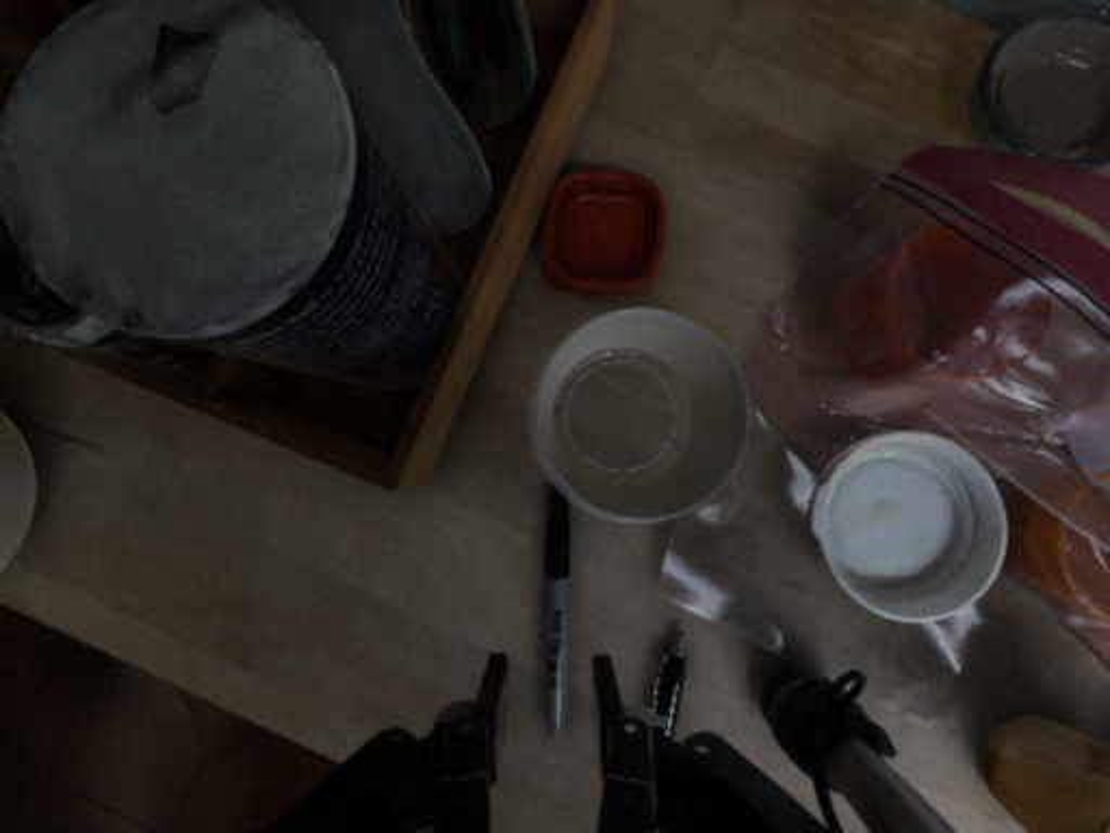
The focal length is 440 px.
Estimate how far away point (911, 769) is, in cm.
24.1
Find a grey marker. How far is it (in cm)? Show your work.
Position in the image: (560, 651)
Endpoints: (557, 579), (557, 739)
Span in pixels = 739 - 579 = 160 px
Real span ~ 8.4 cm
Depth = focal length * real span / span in pixels = 440 * 8.4 / 160 = 23.1 cm
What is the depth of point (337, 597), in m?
0.248
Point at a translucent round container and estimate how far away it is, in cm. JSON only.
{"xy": [605, 424], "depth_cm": 24.6}
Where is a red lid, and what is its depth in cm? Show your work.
Position in the image: (610, 235)
Endpoints: (603, 169), (603, 297)
Span in pixels = 297 - 169 = 128 px
Real span ~ 6.9 cm
Depth = focal length * real span / span in pixels = 440 * 6.9 / 128 = 23.7 cm
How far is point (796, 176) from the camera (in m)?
0.251
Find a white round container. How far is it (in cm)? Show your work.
Position in the image: (915, 497)
Endpoints: (829, 568), (994, 485)
Span in pixels = sqrt((994 - 829)**2 + (568 - 485)**2) = 185 px
Real span ~ 9.6 cm
Depth = focal length * real span / span in pixels = 440 * 9.6 / 185 = 22.8 cm
